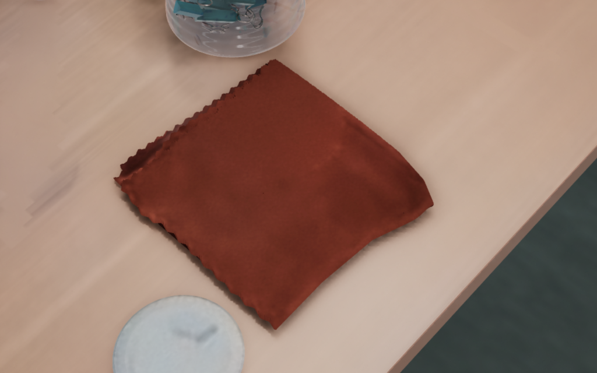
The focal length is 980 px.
Operator: I'd like to know which is nearer the camera: the point at (x=4, y=333) or the point at (x=443, y=78).
a: the point at (x=443, y=78) b: the point at (x=4, y=333)
Robot: b: the point at (x=4, y=333)
Operator: Where along the depth axis is the point at (x=322, y=304), counting from the camera?
a: 87.2 cm b: 28.3 cm c: 59.9 cm d: 41.2 cm
Robot: c: 59.9 cm
Operator: Tell me the distance from the camera to the brown cloth at pixel (x=301, y=169).
a: 64.4 cm b: 112.1 cm
Robot: a: 64.4 cm
Operator: If I'm looking through this camera, how far away is the point at (x=492, y=84)?
a: 325.2 cm b: 193.8 cm c: 115.5 cm d: 68.8 cm
Robot: d: 68.8 cm
